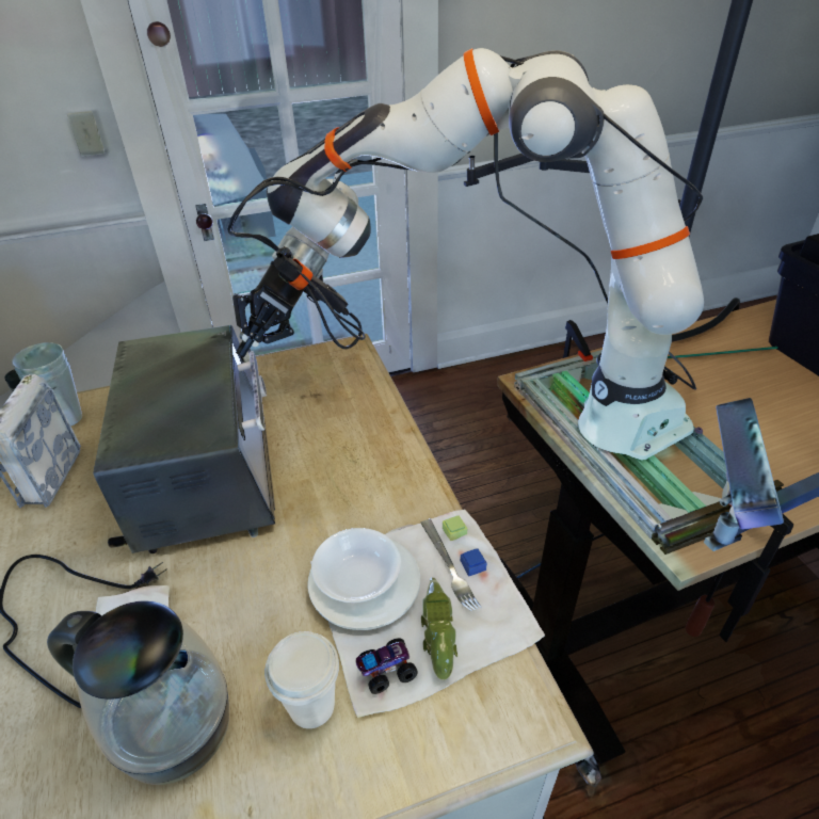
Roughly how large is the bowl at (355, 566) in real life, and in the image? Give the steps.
Actual size ≈ 13.7 cm
Edge pixels: (311, 565), (400, 565)
Apparent size = 400 − 311 = 89 px
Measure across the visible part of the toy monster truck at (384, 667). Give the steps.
Actual size ≈ 6.5 cm
Edge pixels: (364, 676), (409, 657)
Apparent size = √((409 − 364)² + (676 − 657)²) = 49 px
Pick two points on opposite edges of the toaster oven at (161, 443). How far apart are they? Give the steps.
Actual size ≈ 24.6 cm
Edge pixels: (97, 453), (265, 428)
Apparent size = √((265 − 97)² + (453 − 428)²) = 170 px
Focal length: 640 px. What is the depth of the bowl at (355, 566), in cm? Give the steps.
Depth = focal length × actual size ÷ apparent size = 640 × 13.7 ÷ 89 = 98.5 cm
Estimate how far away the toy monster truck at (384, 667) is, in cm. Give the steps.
Depth = focal length × actual size ÷ apparent size = 640 × 6.5 ÷ 49 = 84.9 cm
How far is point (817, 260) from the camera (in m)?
1.380
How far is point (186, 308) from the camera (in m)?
2.392
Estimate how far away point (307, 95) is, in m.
2.103
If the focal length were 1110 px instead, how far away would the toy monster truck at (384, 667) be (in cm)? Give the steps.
Depth = focal length × actual size ÷ apparent size = 1110 × 6.5 ÷ 49 = 147.2 cm
